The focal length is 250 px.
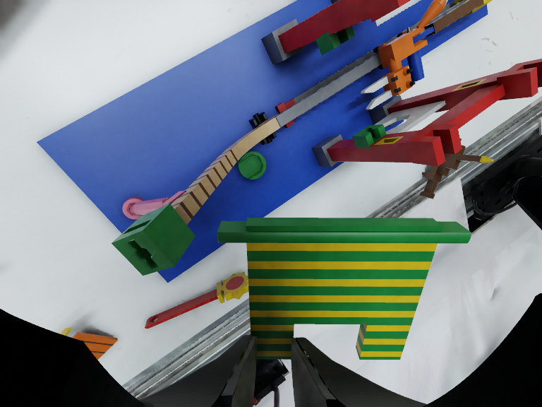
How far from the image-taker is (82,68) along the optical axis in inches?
9.06

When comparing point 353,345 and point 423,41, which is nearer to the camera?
point 423,41

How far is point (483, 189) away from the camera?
418 millimetres

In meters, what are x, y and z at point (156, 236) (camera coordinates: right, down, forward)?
(-0.056, 0.016, 0.123)

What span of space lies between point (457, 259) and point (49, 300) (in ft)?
2.048

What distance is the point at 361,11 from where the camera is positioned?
0.490ft

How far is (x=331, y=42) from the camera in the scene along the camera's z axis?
0.185 m

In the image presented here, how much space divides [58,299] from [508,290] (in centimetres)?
82.6

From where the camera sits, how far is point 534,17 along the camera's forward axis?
1.307 feet

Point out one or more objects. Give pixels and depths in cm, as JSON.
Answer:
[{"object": "striped panel", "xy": [291, 259], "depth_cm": 9.1}, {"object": "brown branching stick", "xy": [432, 178], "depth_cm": 38.3}, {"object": "green block", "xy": [146, 254], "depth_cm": 13.3}, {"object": "fox", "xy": [403, 78], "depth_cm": 26.5}, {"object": "rail", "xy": [351, 75], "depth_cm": 28.0}]

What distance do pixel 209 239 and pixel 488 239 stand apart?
0.537 metres

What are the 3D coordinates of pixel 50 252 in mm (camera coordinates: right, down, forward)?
(-224, 50, 258)

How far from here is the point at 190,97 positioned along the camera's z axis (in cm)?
25.4

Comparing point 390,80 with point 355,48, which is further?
point 355,48

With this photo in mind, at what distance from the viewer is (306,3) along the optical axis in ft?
0.881

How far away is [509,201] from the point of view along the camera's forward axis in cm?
61.6

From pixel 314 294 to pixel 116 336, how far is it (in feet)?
1.026

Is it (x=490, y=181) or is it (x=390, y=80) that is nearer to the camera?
(x=390, y=80)
